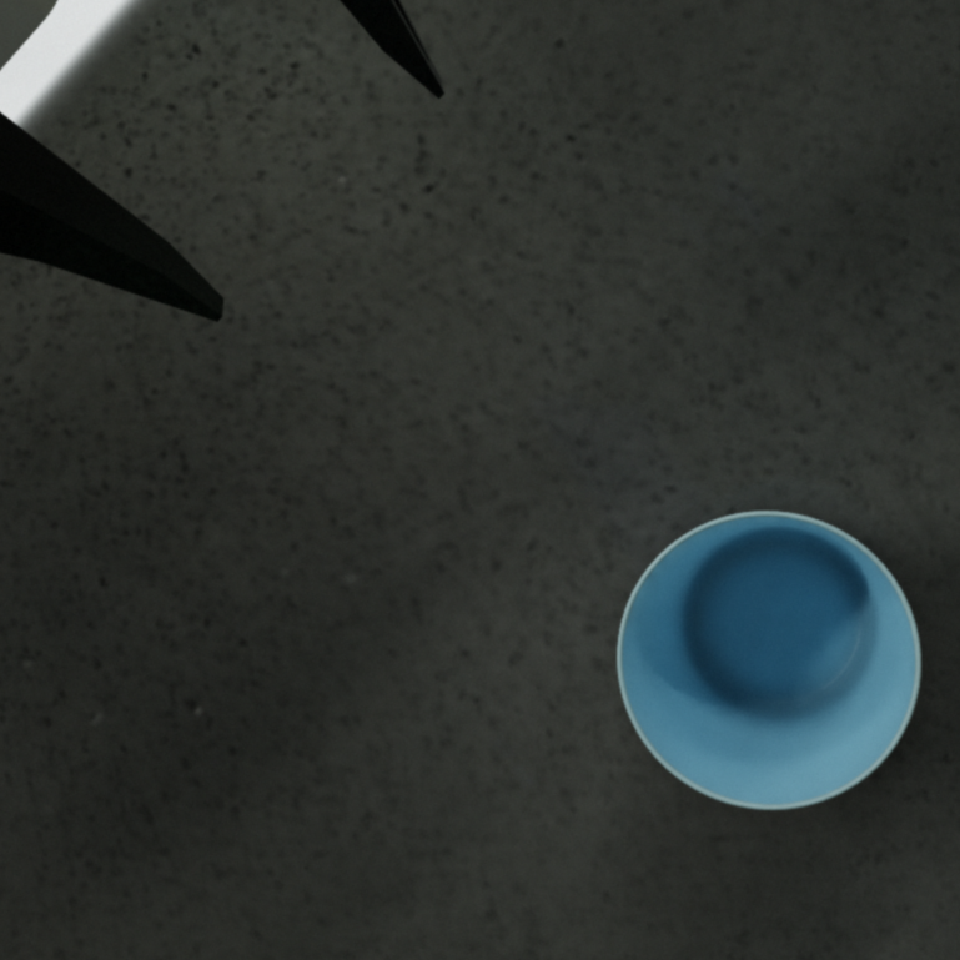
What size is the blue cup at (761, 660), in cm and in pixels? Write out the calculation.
Actual span ~ 7.9 cm
Edges: (617, 660), (921, 660)
Apparent span = 921 - 617 = 304 px
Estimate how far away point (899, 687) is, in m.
0.476
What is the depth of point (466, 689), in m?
0.565
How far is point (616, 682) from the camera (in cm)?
55.6
